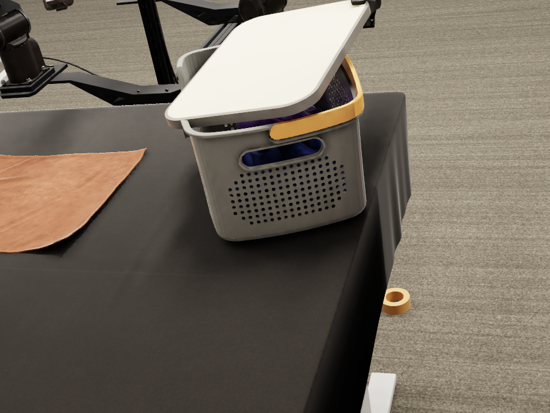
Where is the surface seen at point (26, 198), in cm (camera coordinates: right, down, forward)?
(-44.8, -1.5, 152.4)

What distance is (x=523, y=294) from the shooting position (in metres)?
2.250

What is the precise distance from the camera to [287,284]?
1.173m

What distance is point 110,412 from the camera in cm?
100.8

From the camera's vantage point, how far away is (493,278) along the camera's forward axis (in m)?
2.332

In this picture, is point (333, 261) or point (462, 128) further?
point (462, 128)

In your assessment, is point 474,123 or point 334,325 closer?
point 334,325

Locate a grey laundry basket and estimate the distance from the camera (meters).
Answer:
[221,153], 1.187 meters

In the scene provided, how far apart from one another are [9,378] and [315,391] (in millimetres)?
401

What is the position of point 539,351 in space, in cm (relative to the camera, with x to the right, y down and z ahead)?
(63.6, 34.9, 205.8)

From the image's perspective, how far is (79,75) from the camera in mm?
2003

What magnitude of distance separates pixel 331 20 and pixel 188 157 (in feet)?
1.274

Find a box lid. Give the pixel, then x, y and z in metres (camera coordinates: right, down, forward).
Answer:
(256, 82), at (-0.028, -0.181, 1.240)

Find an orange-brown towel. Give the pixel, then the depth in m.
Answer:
(25, 200), 1.519 m

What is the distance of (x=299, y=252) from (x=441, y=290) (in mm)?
1176

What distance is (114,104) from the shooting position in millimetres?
1979

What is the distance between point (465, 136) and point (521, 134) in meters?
0.189

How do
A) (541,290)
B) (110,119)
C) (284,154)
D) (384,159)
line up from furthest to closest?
(541,290)
(110,119)
(384,159)
(284,154)

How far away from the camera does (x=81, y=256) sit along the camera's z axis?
52.16 inches

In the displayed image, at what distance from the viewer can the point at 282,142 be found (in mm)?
1174
